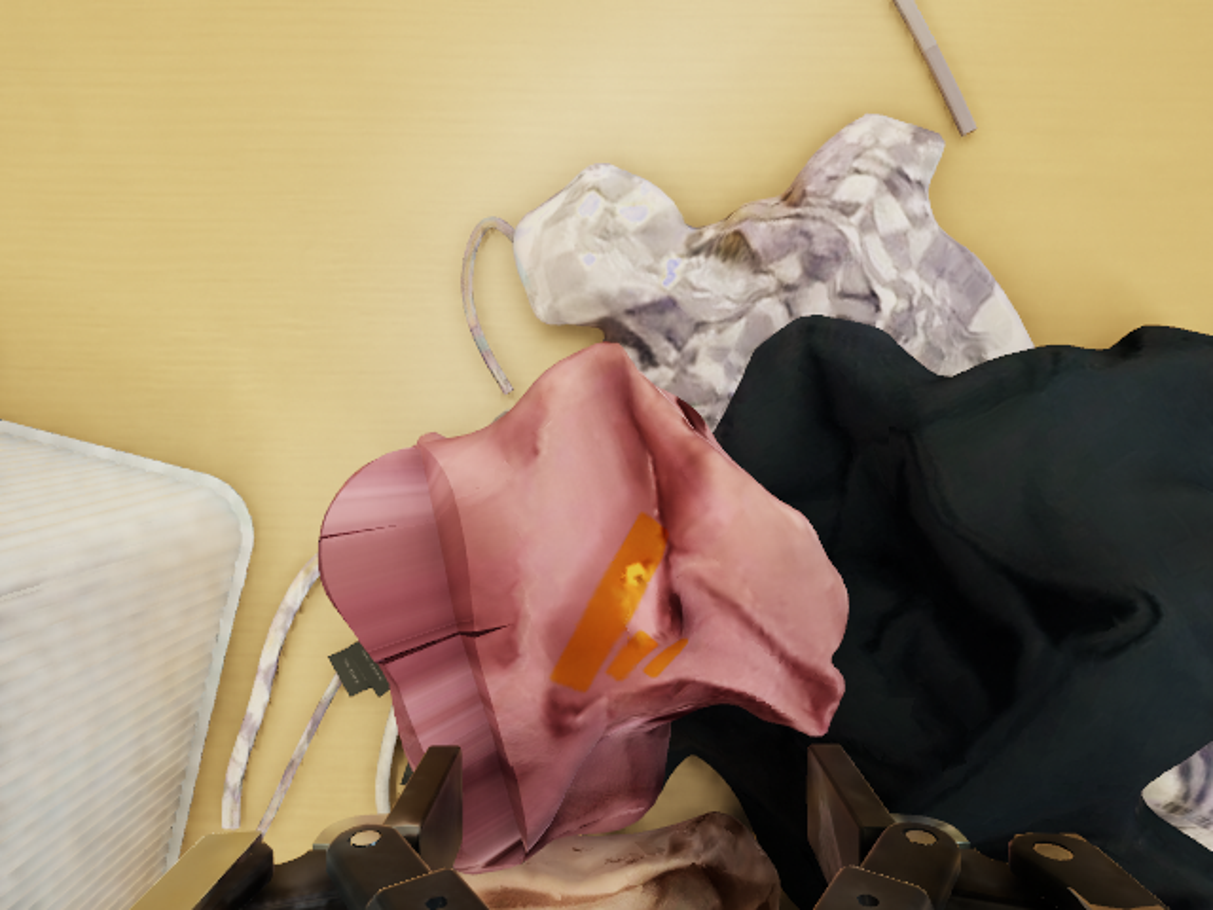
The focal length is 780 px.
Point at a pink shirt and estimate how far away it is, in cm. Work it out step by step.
Pixel: (577, 653)
Edges: (390, 687), (784, 504)
Size in the image = √((784 − 390)² + (687 − 504)²) = 434 px
Real size ≈ 12.2 cm
Distance from the camera = focal length × real size / size in the image = 780 × 12.2 / 434 = 21.9 cm
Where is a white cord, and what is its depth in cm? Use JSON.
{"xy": [381, 774], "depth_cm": 31.8}
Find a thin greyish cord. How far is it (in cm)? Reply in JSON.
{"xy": [958, 116], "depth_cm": 31.1}
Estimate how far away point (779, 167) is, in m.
0.318
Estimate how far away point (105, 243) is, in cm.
31.9
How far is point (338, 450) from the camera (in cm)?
32.4
